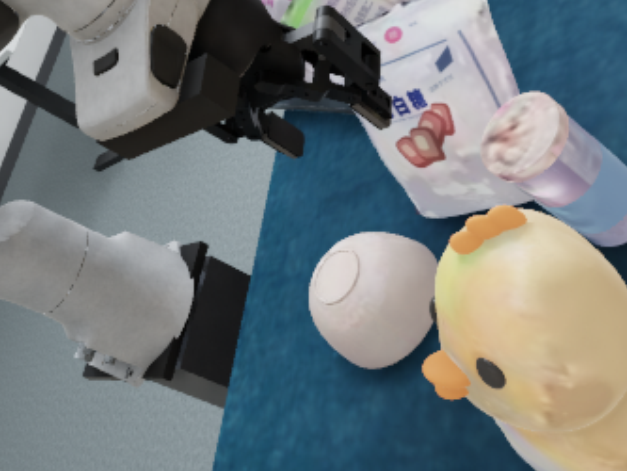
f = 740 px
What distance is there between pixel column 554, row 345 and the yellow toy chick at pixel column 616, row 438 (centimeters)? 6.8 centimetres.
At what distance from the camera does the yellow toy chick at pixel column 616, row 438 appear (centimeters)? 37.3 centimetres.
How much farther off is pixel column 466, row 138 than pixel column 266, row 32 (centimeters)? 12.6 centimetres.
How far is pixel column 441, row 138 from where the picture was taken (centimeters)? 56.1 centimetres.
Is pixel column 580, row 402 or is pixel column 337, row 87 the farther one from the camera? Pixel column 337, row 87.
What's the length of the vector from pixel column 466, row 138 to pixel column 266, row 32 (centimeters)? 19.1 centimetres.
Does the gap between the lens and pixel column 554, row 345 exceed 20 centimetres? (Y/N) Y.
